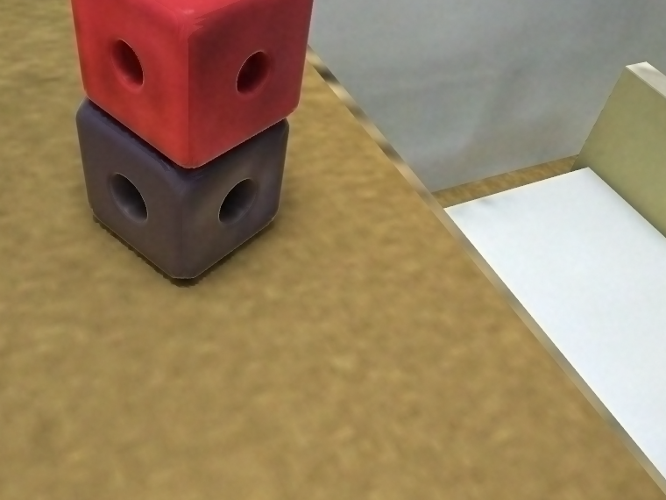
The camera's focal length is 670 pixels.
Tell me the distance from the camera to the spot at (214, 161). 135 millimeters
Distance of the spot at (277, 351) from the lens? 148 millimeters
How far is the spot at (384, 465) from the spot at (70, 125)? 125 millimeters
Give me the range from the camera to the spot at (70, 125). 186 millimeters
So how far away from us is the spot at (404, 483) in this picture? 132 millimeters
